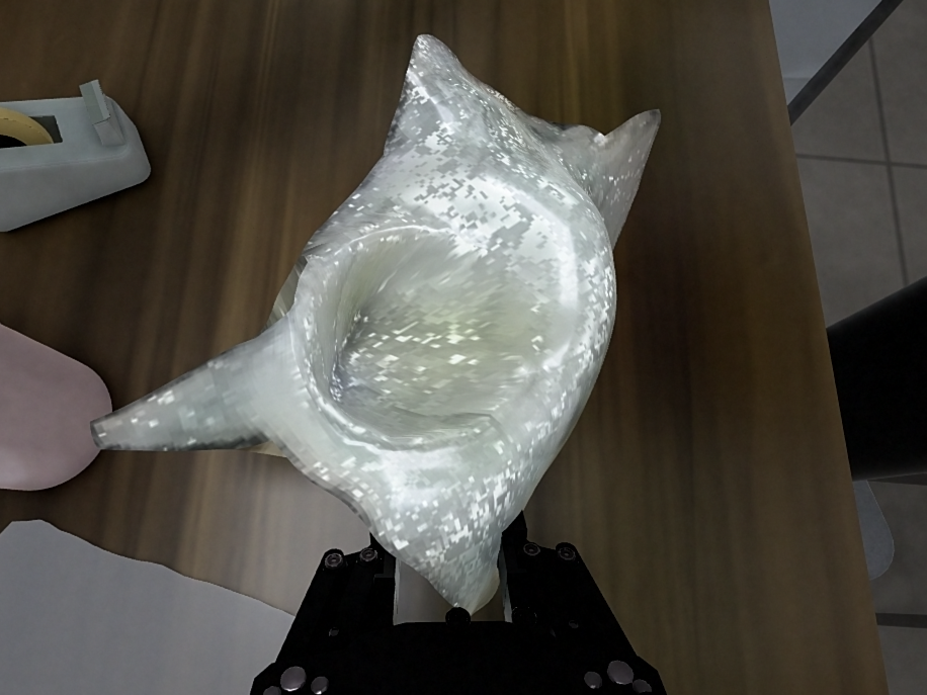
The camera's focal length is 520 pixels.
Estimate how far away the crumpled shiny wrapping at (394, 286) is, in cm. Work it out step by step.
Actual span: about 13.8 cm
Endpoints: (308, 479), (485, 84)
Span in pixels = sqrt((485 - 308)^2 + (479 - 84)^2) = 433 px
Depth = focal length * actual span / span in pixels = 520 * 13.8 / 433 = 16.6 cm
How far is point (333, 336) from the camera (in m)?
0.184
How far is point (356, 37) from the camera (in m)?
0.388
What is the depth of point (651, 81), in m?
0.379
